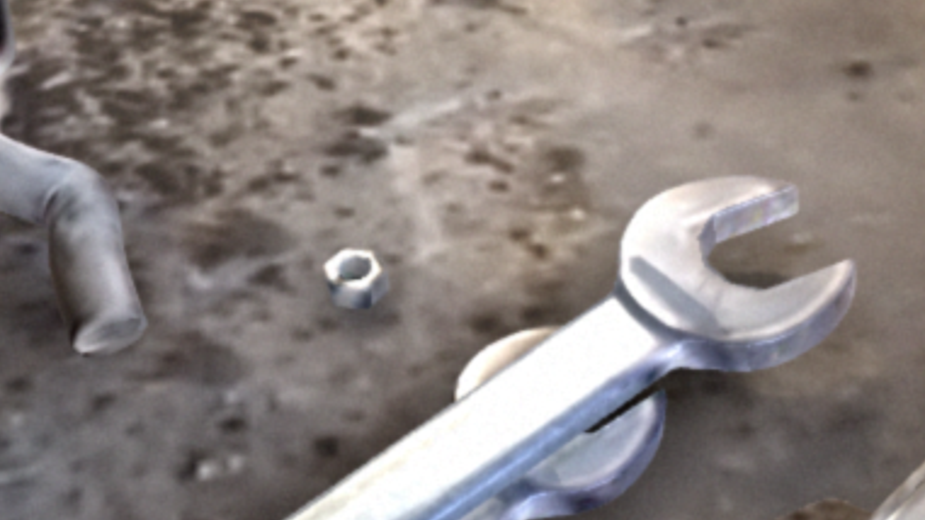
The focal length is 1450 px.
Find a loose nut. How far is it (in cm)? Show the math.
Pixel: (358, 263)
Endpoints: (323, 278), (387, 278)
Size in pixels = 387 − 323 = 64 px
True size ≈ 1.1 cm
Depth = focal length × true size ÷ size in pixels = 1450 × 1.1 ÷ 64 = 24.9 cm
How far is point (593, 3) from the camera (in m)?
0.310
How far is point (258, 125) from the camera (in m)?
0.286
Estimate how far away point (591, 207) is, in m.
0.267
